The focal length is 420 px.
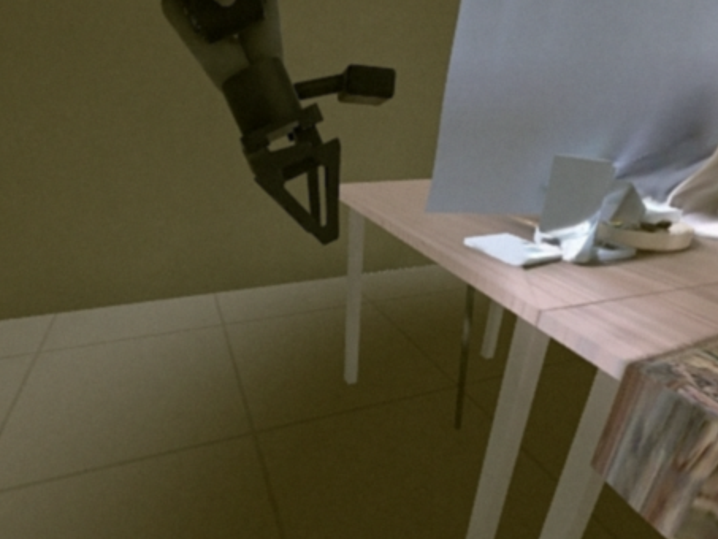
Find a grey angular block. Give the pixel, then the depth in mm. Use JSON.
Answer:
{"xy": [590, 192], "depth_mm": 724}

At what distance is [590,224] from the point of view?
0.745m

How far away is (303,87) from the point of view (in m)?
0.368

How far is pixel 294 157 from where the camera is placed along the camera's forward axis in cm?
31.6

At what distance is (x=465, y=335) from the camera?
1.278 meters

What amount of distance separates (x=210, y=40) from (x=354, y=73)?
114mm

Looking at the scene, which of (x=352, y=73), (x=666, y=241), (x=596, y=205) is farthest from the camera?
(x=666, y=241)

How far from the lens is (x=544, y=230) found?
80.9cm

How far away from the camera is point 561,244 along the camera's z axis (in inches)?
30.43

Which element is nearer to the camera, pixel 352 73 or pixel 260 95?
pixel 260 95

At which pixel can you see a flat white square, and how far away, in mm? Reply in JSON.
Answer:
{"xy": [557, 246], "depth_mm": 778}

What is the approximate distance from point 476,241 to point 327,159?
21.88 inches

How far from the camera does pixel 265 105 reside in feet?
1.123

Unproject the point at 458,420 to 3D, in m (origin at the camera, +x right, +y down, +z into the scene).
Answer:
(0.326, 0.506, 1.405)

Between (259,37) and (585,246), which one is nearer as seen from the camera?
(259,37)

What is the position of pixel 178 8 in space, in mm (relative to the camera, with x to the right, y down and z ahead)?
(-128, -182, 306)

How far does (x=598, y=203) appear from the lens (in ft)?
2.413

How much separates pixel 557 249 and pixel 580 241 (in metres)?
0.039

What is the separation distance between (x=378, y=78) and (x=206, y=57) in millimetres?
136
